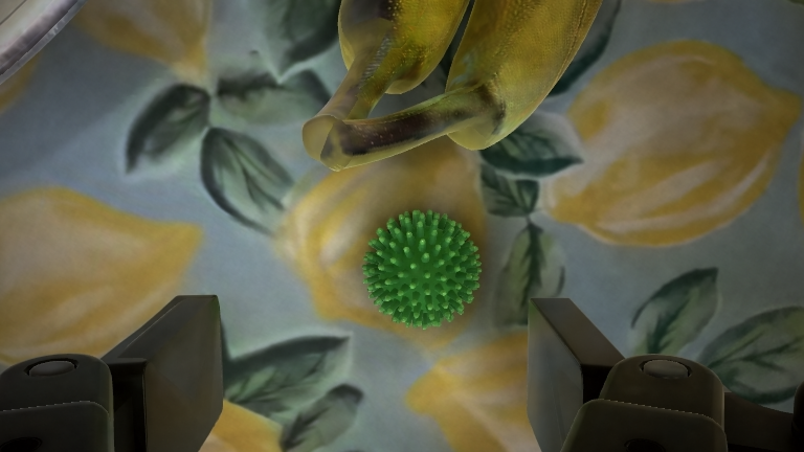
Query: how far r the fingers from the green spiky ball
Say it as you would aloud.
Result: Nine centimetres.
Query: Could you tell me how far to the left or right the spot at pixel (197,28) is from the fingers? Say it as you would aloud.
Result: Left by six centimetres.
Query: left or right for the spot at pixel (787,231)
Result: Right.
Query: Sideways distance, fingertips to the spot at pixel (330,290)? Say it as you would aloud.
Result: Left by two centimetres.
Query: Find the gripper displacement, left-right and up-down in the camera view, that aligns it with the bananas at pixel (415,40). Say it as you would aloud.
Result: Right by one centimetre, then up by six centimetres.
